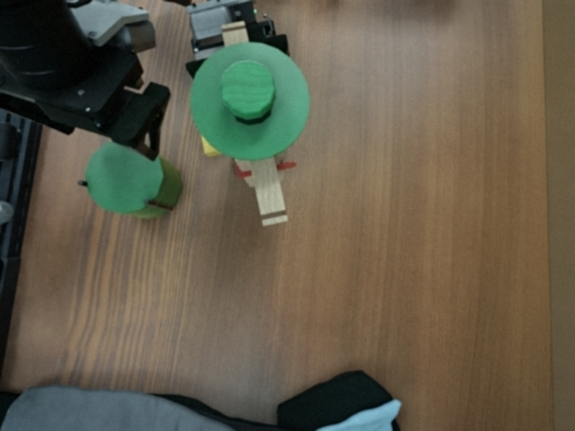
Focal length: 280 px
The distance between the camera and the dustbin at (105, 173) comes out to 0.327m.
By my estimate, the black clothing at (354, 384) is 0.358m from the camera.
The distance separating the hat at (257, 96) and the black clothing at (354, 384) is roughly 0.358m.
